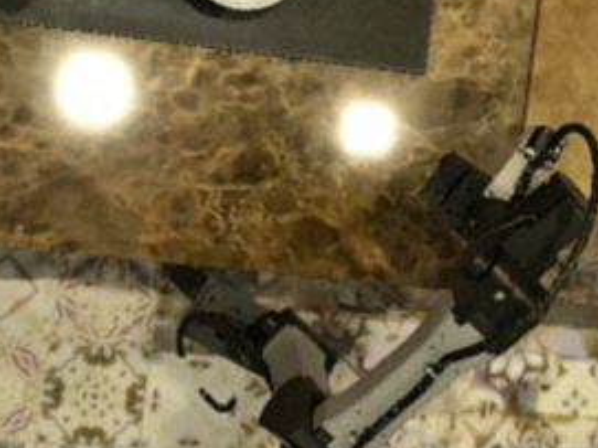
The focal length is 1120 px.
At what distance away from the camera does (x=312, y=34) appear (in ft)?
4.903

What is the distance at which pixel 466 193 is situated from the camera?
1143 mm

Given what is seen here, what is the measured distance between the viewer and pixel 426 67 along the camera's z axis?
1.536 m

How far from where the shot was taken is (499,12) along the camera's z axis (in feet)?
5.121

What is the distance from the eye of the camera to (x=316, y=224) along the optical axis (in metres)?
1.520

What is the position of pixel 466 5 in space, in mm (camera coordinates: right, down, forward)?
(237, -308, 1549)

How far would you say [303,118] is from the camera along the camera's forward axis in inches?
59.29

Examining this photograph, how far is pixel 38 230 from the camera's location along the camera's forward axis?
1.437m

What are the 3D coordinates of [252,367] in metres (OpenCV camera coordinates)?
(-0.060, 0.186, 1.477)

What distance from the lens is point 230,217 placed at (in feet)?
4.896

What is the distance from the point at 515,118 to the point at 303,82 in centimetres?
31.4

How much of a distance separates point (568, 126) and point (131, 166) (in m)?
0.628

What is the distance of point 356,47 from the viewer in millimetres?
1510

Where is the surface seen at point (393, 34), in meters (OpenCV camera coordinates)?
(0.131, -0.262, 1.521)

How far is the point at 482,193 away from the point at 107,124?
1.777 feet
